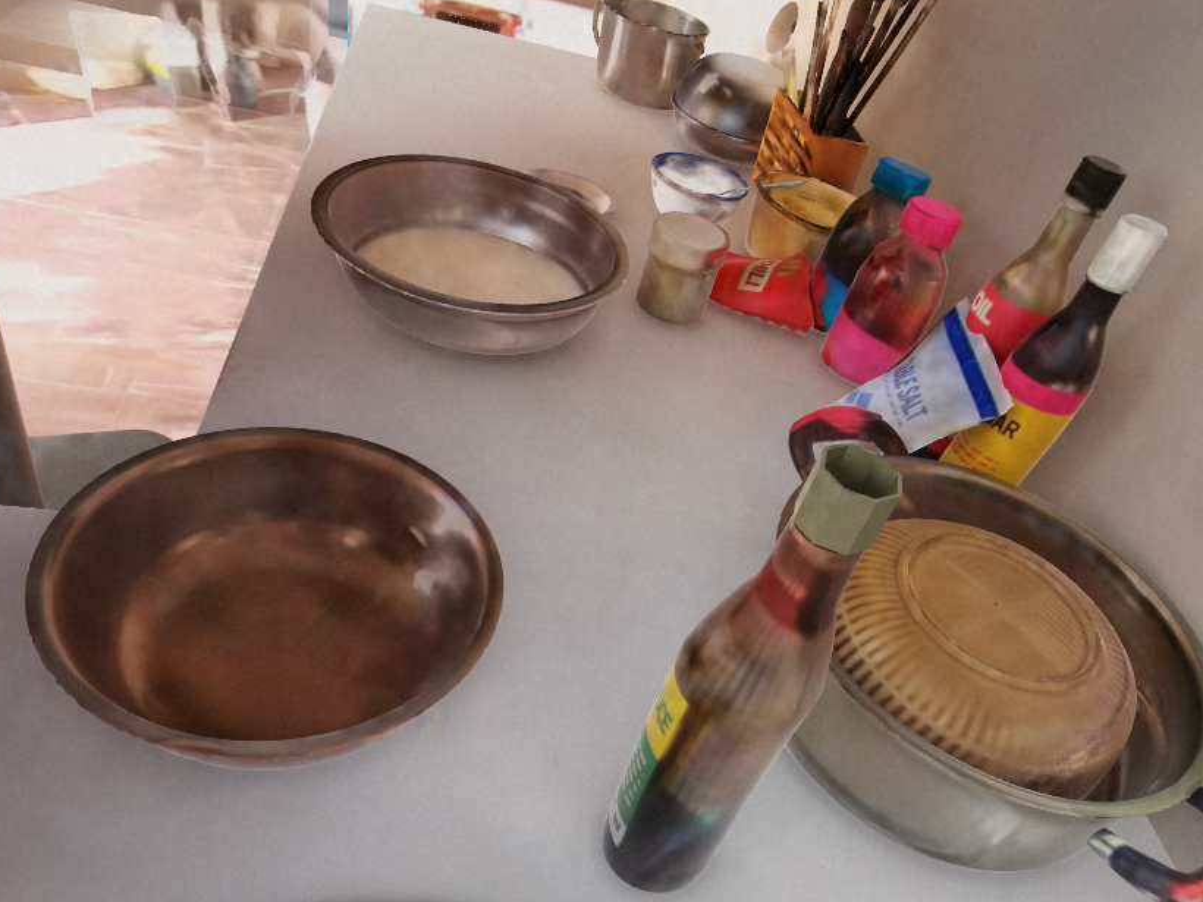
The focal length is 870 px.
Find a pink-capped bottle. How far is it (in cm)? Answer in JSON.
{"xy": [878, 320], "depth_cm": 75.0}
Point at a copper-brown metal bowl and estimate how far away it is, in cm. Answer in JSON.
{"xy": [327, 556], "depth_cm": 49.0}
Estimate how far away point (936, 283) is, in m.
0.731
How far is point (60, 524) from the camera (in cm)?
39.0
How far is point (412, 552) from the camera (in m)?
0.485
